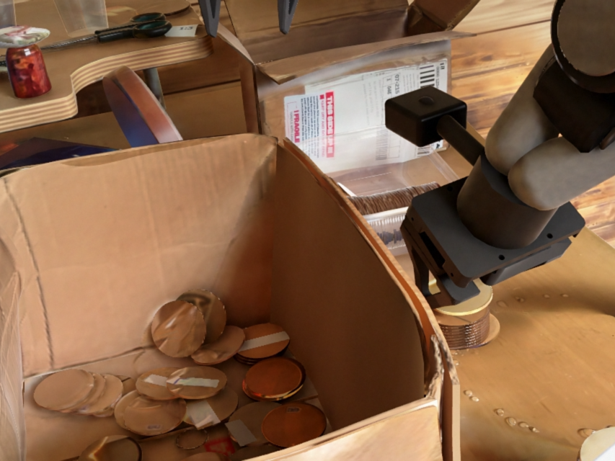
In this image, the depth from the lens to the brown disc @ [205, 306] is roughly 75.4 centimetres.
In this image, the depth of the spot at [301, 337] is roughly 71.9 centimetres.
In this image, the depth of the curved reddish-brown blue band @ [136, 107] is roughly 74.8 centimetres.
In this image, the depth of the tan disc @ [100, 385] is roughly 71.8 centimetres.
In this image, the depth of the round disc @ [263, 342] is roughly 74.5 centimetres.
